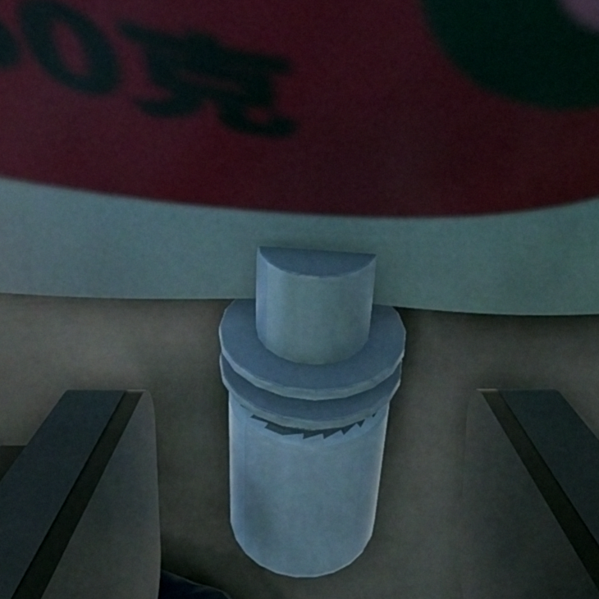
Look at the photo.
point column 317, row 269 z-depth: 0.067 m.
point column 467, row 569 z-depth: 0.080 m.
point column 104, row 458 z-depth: 0.062 m.
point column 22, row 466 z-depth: 0.060 m.
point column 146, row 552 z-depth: 0.076 m.
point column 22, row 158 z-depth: 0.064 m.
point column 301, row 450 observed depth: 0.073 m.
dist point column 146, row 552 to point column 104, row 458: 0.017 m.
